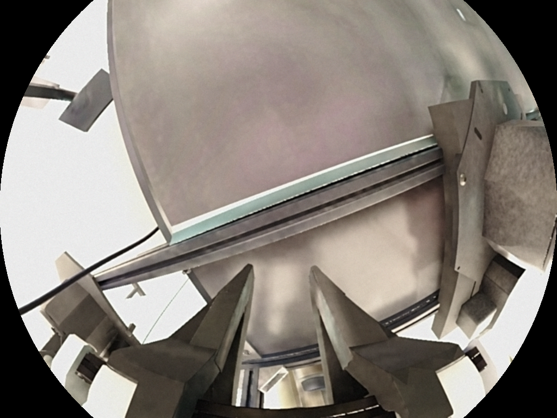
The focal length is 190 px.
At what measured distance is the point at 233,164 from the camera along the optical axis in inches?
4.94

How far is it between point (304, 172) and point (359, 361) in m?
0.111

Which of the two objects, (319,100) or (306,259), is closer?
(319,100)

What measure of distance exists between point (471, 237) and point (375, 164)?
0.357ft

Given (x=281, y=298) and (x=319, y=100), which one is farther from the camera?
(x=281, y=298)

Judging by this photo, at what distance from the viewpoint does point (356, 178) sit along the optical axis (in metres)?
0.111

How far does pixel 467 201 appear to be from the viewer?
0.300 ft

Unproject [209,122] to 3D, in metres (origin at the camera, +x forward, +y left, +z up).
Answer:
(0.117, 0.047, 0.060)

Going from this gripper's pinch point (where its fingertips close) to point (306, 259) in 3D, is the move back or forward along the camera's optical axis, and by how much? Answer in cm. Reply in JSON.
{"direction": "forward", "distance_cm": 4.4}

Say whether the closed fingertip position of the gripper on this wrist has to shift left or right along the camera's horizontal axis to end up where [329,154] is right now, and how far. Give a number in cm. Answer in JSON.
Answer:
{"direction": "right", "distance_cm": 3.3}

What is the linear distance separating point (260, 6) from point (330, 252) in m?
0.207

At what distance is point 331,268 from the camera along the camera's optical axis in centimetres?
15.0

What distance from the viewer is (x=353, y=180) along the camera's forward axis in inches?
4.35

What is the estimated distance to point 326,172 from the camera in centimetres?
12.6

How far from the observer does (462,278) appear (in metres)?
0.114

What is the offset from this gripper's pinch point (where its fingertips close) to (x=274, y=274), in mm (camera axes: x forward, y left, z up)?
(48, 5, -18)

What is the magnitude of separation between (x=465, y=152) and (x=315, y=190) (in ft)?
0.372

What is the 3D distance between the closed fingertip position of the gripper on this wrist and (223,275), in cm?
7.2

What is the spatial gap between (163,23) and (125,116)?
0.090m

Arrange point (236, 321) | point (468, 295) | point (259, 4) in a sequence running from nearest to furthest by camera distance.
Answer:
point (236, 321), point (259, 4), point (468, 295)

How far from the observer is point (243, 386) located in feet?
0.482

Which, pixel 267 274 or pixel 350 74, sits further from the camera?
pixel 267 274

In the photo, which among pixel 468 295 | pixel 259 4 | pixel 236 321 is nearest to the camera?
pixel 236 321

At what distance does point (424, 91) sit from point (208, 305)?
0.205 m

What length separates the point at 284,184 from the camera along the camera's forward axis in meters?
0.130

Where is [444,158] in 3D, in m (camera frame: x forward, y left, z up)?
(0.103, -0.125, 0.038)

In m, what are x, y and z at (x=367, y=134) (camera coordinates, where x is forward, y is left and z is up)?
(0.119, -0.063, 0.052)
